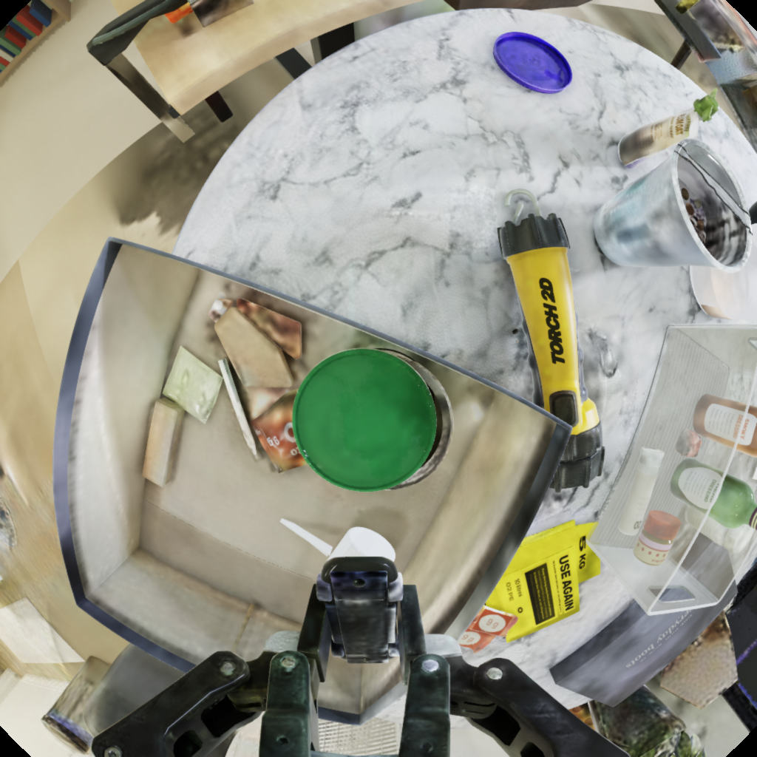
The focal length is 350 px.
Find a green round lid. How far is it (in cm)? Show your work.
Position in the image: (347, 426)
Opposite edges: (292, 420), (436, 420)
Size in pixels = 436 - 292 = 144 px
True size: about 8.6 cm
Depth = focal length * true size / size in pixels = 350 * 8.6 / 144 = 20.9 cm
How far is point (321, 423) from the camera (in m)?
0.208
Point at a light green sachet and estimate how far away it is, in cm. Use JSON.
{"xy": [182, 388], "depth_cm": 26.4}
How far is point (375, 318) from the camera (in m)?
0.270
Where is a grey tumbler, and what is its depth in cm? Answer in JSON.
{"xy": [624, 231], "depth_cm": 21.4}
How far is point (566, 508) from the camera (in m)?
0.299
